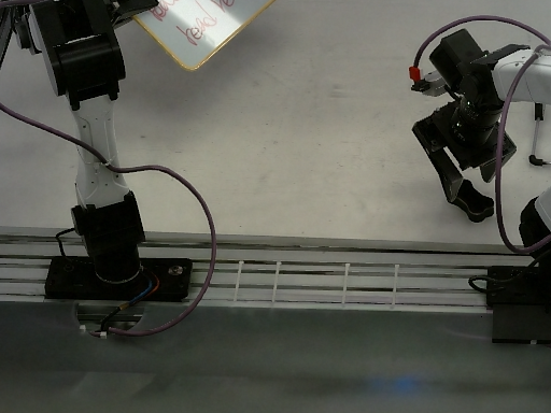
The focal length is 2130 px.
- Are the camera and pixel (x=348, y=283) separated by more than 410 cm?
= Nope
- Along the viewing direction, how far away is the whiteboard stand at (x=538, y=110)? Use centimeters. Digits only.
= 316
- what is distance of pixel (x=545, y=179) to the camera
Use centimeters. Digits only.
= 308
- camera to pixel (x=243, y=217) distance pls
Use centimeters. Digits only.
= 305
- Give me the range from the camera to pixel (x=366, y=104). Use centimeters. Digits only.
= 322
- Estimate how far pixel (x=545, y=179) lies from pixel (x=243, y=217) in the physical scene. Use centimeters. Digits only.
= 44
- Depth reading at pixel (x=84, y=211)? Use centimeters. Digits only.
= 288
